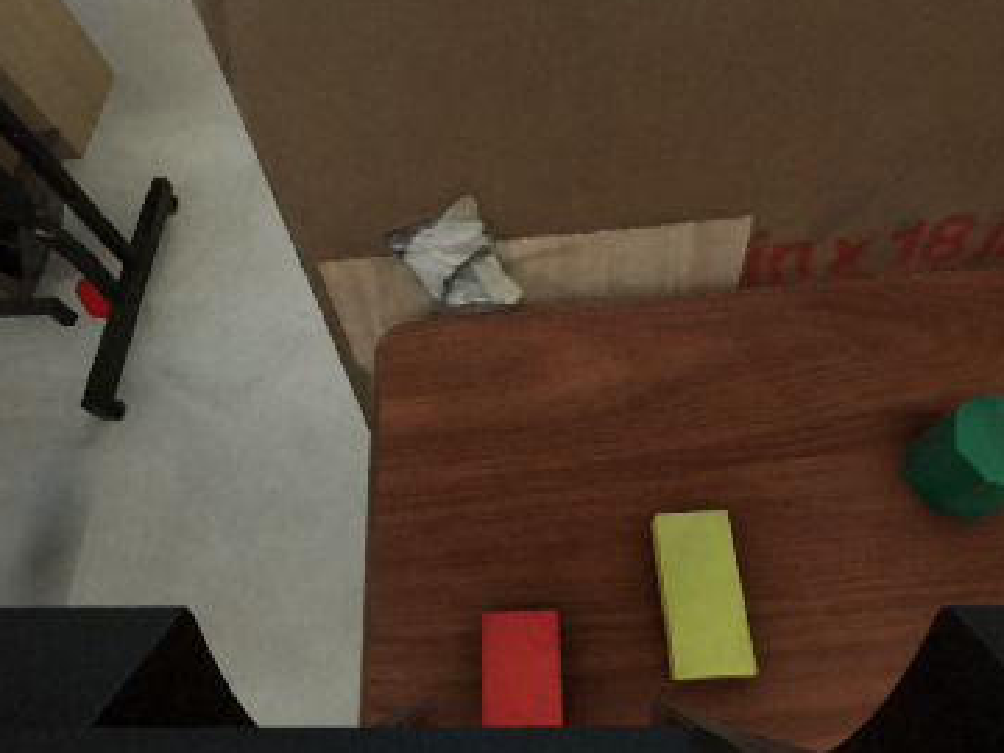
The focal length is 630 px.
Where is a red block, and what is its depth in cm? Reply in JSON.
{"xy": [520, 693], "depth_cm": 22.7}
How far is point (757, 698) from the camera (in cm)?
23.6
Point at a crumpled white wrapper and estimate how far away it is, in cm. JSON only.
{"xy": [464, 238], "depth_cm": 30.4}
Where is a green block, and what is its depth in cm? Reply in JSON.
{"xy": [977, 455], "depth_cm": 23.3}
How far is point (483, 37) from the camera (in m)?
0.241
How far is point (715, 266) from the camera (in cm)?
33.0
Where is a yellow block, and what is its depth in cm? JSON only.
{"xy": [693, 612], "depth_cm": 23.6}
